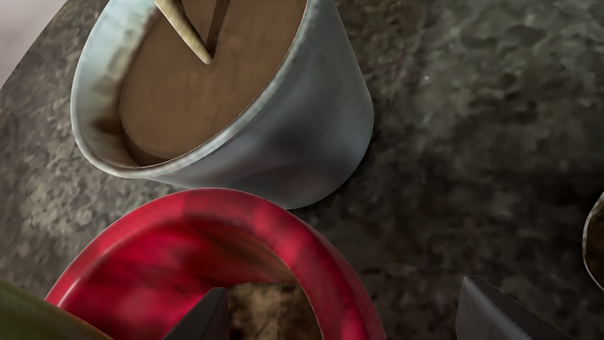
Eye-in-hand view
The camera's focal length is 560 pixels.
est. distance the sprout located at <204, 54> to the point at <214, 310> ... 7.4 in
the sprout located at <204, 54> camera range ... 10.5 in
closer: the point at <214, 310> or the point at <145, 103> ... the point at <214, 310>
